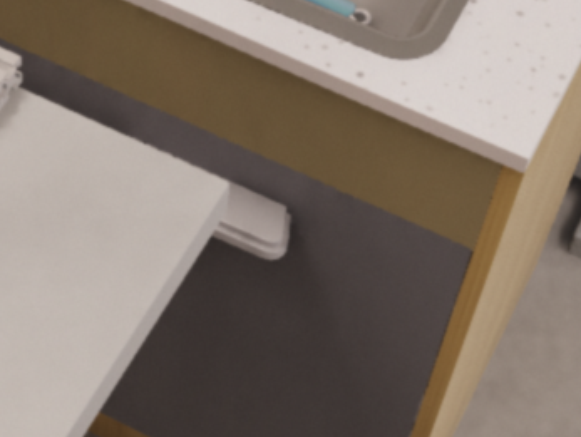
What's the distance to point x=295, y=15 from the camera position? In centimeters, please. 88.2 centimetres
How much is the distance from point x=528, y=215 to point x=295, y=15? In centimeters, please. 25.3 centimetres
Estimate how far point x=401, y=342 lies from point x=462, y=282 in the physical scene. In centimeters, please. 7.8 centimetres
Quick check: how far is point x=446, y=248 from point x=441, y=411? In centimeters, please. 18.7 centimetres
